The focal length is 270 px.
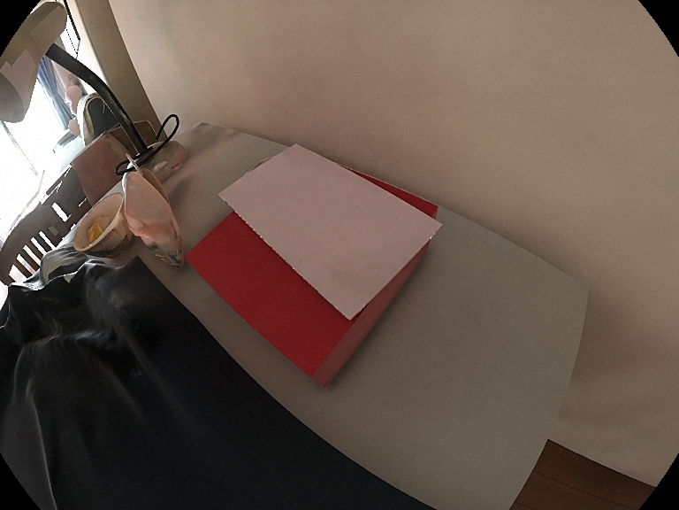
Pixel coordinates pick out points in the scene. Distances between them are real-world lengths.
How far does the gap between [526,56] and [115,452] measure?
499mm

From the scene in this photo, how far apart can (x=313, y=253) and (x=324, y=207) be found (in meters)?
0.045

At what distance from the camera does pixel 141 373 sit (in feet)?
0.612

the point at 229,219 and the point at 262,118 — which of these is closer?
the point at 229,219

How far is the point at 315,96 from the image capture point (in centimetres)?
30.2

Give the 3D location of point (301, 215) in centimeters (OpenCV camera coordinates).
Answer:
(-3.0, -3.1, 21.1)

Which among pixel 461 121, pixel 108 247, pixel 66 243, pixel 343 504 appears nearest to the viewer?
pixel 343 504

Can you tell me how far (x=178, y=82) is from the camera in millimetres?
482

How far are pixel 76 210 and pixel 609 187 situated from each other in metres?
1.196

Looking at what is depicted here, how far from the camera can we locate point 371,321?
19.9 cm

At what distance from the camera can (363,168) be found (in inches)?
13.83

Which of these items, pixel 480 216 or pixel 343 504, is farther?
pixel 480 216

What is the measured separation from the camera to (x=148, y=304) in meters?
0.225

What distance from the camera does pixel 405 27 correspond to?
173mm

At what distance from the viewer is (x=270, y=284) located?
18.0 centimetres

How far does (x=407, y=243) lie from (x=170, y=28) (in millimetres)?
619

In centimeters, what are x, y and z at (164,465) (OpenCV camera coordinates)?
(-15.0, 18.1, 14.8)
